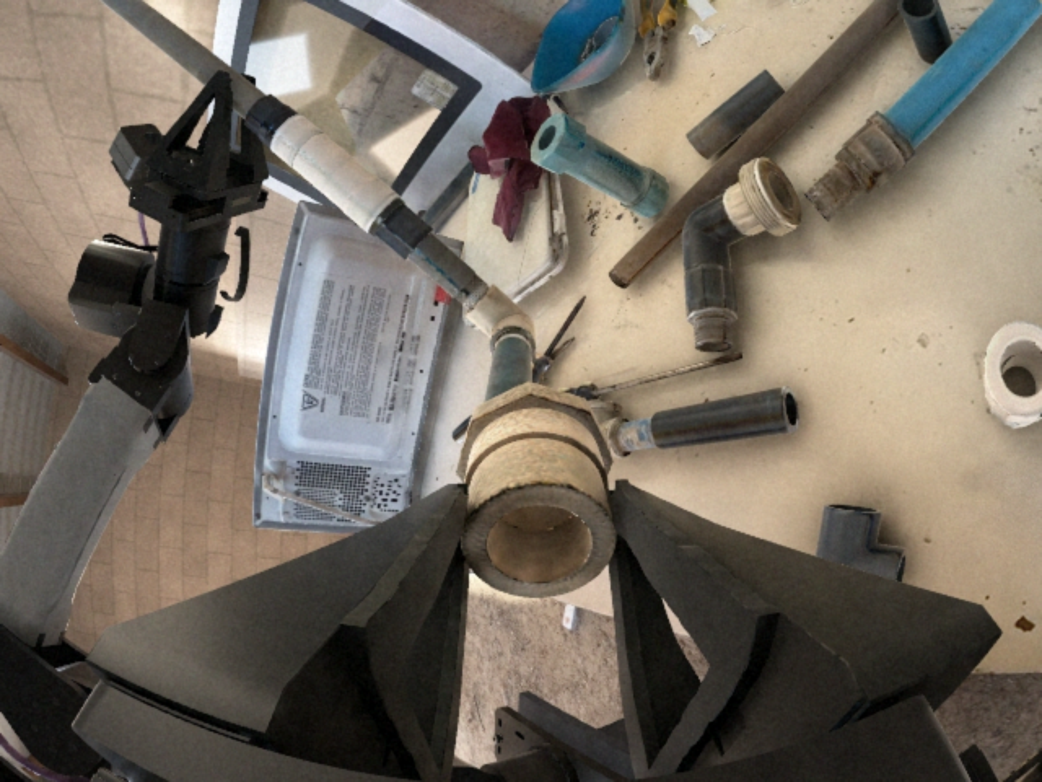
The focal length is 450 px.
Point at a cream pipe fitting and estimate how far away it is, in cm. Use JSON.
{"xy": [552, 468], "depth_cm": 8.7}
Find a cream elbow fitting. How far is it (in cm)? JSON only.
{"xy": [502, 316], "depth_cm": 27.5}
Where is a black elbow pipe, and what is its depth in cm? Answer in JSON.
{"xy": [713, 230], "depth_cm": 26.9}
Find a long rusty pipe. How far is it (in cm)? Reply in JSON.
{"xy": [753, 139], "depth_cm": 25.5}
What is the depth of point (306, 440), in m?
0.560
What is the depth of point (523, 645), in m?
1.604
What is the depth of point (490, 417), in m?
0.111
